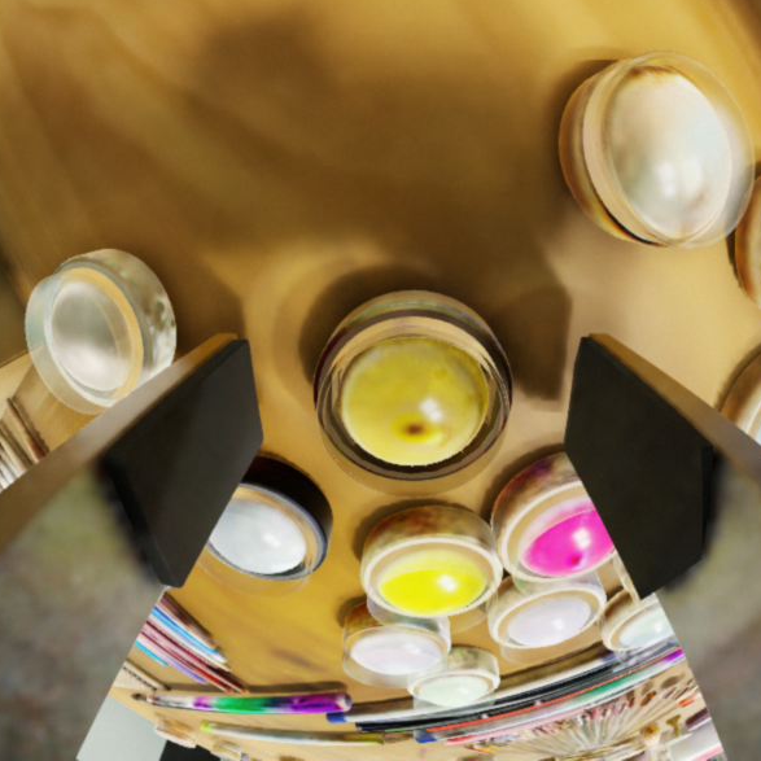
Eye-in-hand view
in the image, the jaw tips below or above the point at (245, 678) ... above
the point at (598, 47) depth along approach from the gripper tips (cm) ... 1
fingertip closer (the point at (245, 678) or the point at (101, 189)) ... point at (101, 189)
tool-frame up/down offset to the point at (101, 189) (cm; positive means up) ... +4
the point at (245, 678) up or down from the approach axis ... down
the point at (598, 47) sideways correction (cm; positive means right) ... +4
